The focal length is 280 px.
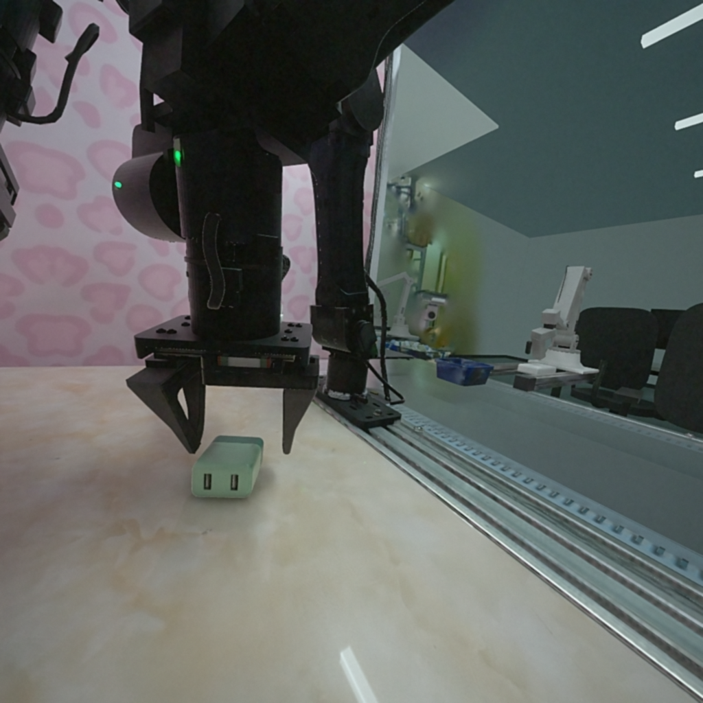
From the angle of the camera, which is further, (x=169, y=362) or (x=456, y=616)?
(x=169, y=362)

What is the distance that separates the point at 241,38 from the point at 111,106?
1.899 feet

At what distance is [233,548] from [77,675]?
0.068 m

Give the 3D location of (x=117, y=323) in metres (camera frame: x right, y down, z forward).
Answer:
(-0.442, -0.054, 0.523)

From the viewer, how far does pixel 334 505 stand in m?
0.206

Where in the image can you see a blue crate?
(465,369)

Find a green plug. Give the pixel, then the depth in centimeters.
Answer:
[233, 470], 19.5 centimeters

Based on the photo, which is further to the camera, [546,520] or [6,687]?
[546,520]

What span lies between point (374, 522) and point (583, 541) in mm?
150

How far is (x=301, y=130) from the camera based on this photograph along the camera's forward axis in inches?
6.72

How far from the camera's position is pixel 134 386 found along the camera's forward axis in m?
0.167

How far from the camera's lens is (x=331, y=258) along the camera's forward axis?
1.164 feet

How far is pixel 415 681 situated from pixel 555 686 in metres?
0.059

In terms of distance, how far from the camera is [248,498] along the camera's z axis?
0.666 feet

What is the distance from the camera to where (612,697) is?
11.4 centimetres

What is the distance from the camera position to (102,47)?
17.83 inches

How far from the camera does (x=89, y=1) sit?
437 mm

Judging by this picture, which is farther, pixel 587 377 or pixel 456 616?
pixel 587 377

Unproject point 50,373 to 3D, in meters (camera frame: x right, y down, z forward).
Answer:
(-0.440, 0.033, 0.405)
